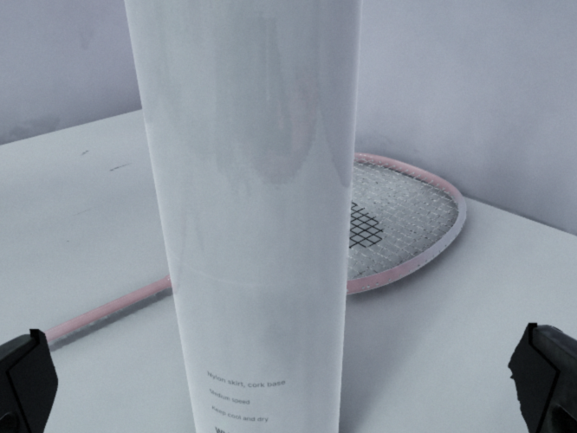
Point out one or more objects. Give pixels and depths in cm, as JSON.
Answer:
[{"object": "badminton racket", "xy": [405, 268], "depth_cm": 33.8}]

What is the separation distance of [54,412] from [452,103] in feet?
1.273

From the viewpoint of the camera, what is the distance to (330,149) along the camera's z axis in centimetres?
13.9

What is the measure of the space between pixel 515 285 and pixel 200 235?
0.268 metres

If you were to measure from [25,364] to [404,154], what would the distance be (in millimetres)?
458

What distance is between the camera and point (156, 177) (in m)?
0.151

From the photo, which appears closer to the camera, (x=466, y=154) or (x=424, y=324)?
(x=424, y=324)

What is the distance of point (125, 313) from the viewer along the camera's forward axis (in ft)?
1.051

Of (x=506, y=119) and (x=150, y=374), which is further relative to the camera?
(x=506, y=119)

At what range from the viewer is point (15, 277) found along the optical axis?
0.355 m

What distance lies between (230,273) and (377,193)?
0.327 m

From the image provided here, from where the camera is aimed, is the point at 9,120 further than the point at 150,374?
Yes

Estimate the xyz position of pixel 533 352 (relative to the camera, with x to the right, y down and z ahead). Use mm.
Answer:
(45, 25, 91)

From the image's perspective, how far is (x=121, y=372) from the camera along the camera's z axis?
0.909 feet

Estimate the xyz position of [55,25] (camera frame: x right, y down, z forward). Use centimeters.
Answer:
(-26.9, -22.0, 58.2)

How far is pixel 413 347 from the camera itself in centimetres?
29.0

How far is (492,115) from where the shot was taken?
0.429 m

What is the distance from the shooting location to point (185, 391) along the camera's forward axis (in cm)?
26.5
